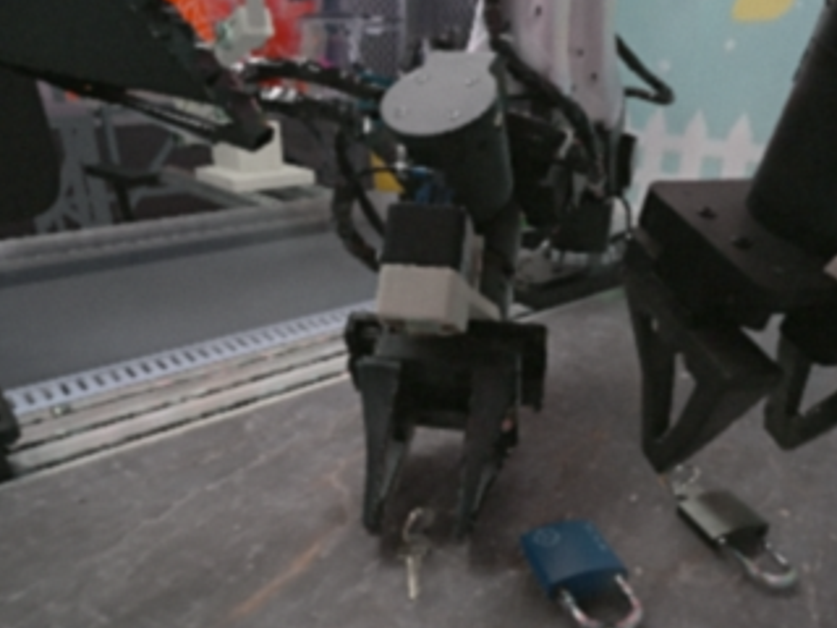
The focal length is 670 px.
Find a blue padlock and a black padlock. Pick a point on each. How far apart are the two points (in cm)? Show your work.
Blue padlock: at (553, 550), depth ≈ 29.6 cm
Black padlock: at (723, 511), depth ≈ 32.7 cm
Difference across the image ≈ 8.8 cm
Depth difference = 32.7 − 29.6 = 3.1 cm
Distance = √(difference across the image² + depth difference²) = √(8.8² + 3.1²) = 9.3 cm
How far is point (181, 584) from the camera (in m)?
0.30
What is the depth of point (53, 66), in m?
0.21
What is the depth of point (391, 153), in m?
0.28
